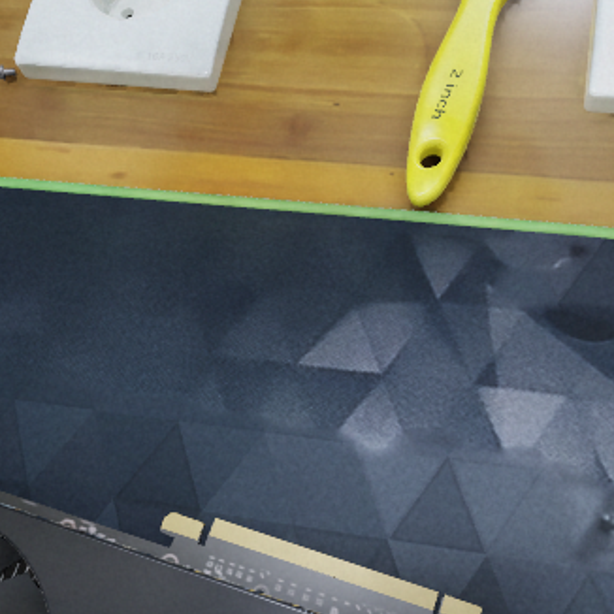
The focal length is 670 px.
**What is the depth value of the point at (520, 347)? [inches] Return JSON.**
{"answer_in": 8.4}

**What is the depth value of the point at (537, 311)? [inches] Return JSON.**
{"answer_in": 8.6}

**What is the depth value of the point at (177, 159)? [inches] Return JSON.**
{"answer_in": 10.8}

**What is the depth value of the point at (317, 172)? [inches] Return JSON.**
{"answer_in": 10.3}

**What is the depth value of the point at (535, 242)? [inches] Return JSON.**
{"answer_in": 9.1}

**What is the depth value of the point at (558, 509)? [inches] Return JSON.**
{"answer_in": 7.4}

